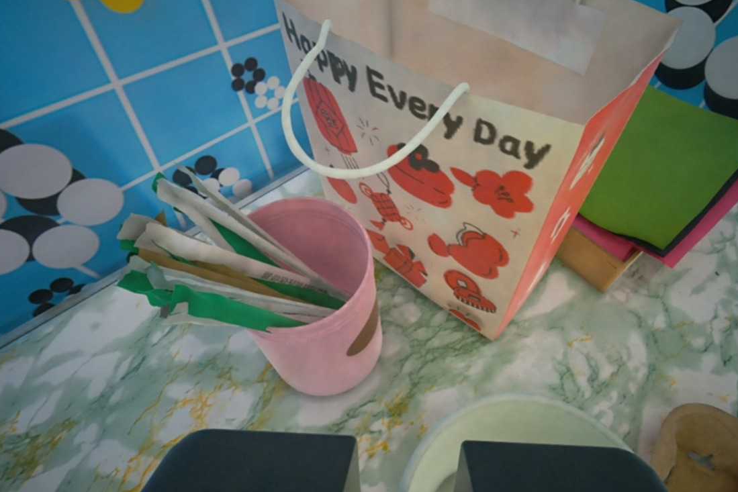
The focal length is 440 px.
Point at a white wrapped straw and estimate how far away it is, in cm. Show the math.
Pixel: (197, 218)
Edges: (157, 185), (232, 247)
Size in pixels = √((232 − 157)² + (247 − 185)²) = 97 px
Real size ≈ 6.3 cm
Depth = focal length × real size ÷ size in pixels = 440 × 6.3 ÷ 97 = 28.6 cm
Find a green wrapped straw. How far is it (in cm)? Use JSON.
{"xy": [266, 317], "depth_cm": 26.4}
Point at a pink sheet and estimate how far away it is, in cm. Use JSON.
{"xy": [682, 249], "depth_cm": 40.0}
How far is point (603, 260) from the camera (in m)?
0.415
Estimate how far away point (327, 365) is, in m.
0.329
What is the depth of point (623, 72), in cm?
27.5
